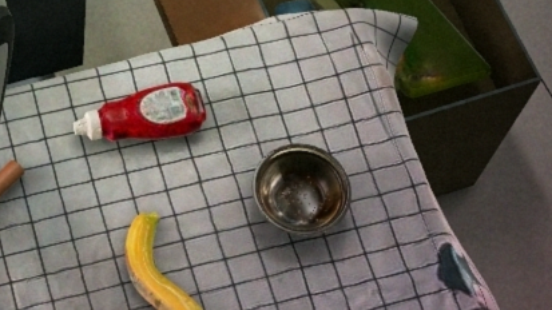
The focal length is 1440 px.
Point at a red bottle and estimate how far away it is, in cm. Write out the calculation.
Position in the image: (166, 108)
Edges: (100, 122), (204, 104)
Size in pixels = sqrt((204 - 100)^2 + (122 - 104)^2) = 106 px
True size: about 14.5 cm
Depth = focal length * true size / size in pixels = 1440 * 14.5 / 106 = 197.0 cm
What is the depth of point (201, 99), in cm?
197.5
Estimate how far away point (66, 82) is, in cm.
201.7
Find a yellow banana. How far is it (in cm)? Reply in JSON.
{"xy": [150, 279], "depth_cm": 186.2}
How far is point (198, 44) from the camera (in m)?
2.06
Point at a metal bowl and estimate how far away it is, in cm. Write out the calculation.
Position in the image: (281, 187)
Edges: (256, 167), (347, 212)
Size in pixels = sqrt((347 - 256)^2 + (212 - 167)^2) = 102 px
True size: about 13.4 cm
Depth = focal length * true size / size in pixels = 1440 * 13.4 / 102 = 189.2 cm
